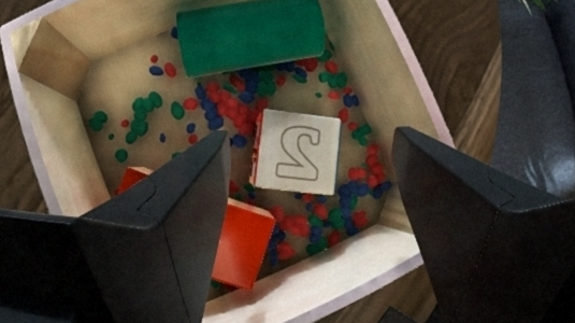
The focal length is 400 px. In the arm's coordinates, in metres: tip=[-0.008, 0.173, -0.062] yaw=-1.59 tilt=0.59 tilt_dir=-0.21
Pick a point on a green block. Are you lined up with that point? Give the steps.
Green block: pixel (258, 39)
Where the gripper would land: (293, 151)
Error right in the image ≈ -0.012 m
Error up in the image ≈ 0.044 m
Image right, in the arm's axes = (cos(yaw), sin(yaw)) = (cos(-1.59), sin(-1.59)) = (-0.019, -1.000)
Image up, in the arm's axes = (-sin(yaw), cos(yaw)) = (1.000, -0.019)
Move = error right × image right + error up × image up = -0.012 × (-0.019, -1.000) + 0.044 × (1.000, -0.019) = (0.044, 0.011) m
Goal = tip + move = (-0.008, 0.173) + (0.044, 0.011) = (0.036, 0.184) m
Length of the move = √(0.044² + 0.011²) = 0.045 m
Lined up (within 0.02 m)? 0.045 ≥ 0.02, so no
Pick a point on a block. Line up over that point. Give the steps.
Block: pixel (299, 148)
Where the gripper would land: (293, 151)
Error right in the image ≈ 0.003 m
Error up in the image ≈ 0.001 m
Image right, in the arm's axes = (cos(yaw), sin(yaw)) = (cos(-1.59), sin(-1.59)) = (-0.019, -1.000)
Image up, in the arm's axes = (-sin(yaw), cos(yaw)) = (1.000, -0.019)
Move = error right × image right + error up × image up = 0.003 × (-0.019, -1.000) + 0.001 × (1.000, -0.019) = (0.001, -0.003) m
Goal = tip + move = (-0.008, 0.173) + (0.001, -0.003) = (-0.007, 0.170) m
Length of the move = √(0.001² + (-0.003)²) = 0.003 m
Lined up before the move (within 0.02 m)? 0.003 < 0.02, so yes
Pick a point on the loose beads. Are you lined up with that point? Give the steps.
Loose beads: pixel (346, 223)
Where the gripper would land: (293, 151)
Error right in the image ≈ 0.029 m
Error up in the image ≈ -0.032 m
Image right, in the arm's axes = (cos(yaw), sin(yaw)) = (cos(-1.59), sin(-1.59)) = (-0.019, -1.000)
Image up, in the arm's axes = (-sin(yaw), cos(yaw)) = (1.000, -0.019)
Move = error right × image right + error up × image up = 0.029 × (-0.019, -1.000) + (-0.032) × (1.000, -0.019) = (-0.033, -0.028) m
Goal = tip + move = (-0.008, 0.173) + (-0.033, -0.028) = (-0.041, 0.145) m
Length of the move = √((-0.033)² + (-0.028)²) = 0.043 m
Lined up (within 0.02 m)? 0.043 ≥ 0.02, so no
